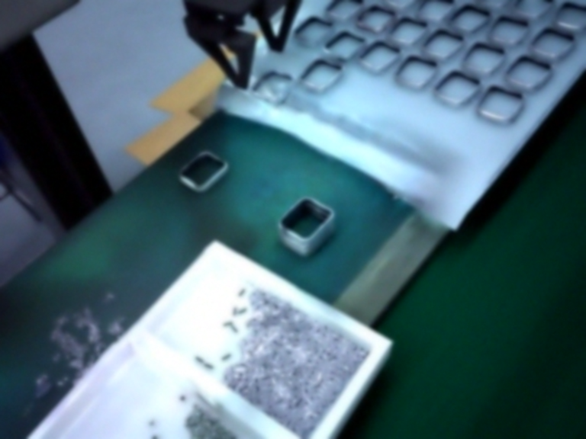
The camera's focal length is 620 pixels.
What's the front-to-back distance from the white divided tray near [125, 385] to point [564, 27], relative to the camera?
[a] 8.3cm [b] 17.2cm
Answer: b
How far is point [136, 88] from me, looking through this camera?
[a] 320.2cm [b] 63.4cm [c] 108.8cm [d] 186.7cm
Answer: d
depth from camera for point [136, 269]
[a] 112.5cm [b] 58.1cm
Answer: b
Give me the range from the camera to point [173, 141].
[a] 119.4cm [b] 216.5cm
Answer: a
